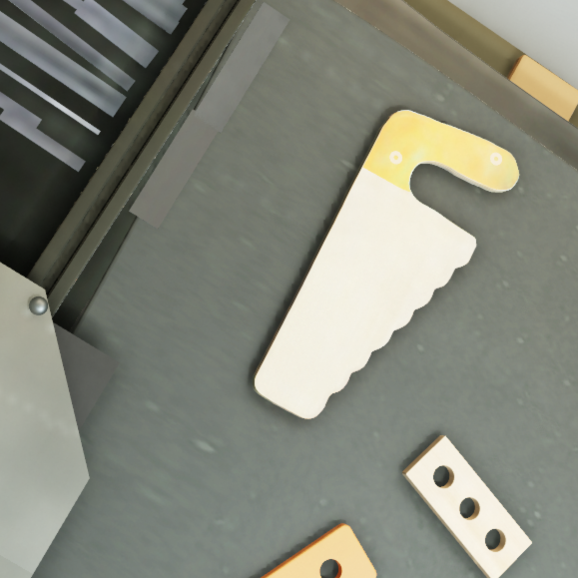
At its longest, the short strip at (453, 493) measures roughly 7.2 cm.
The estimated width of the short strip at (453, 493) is 2.9 cm.
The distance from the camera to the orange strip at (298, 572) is 51.7 cm.
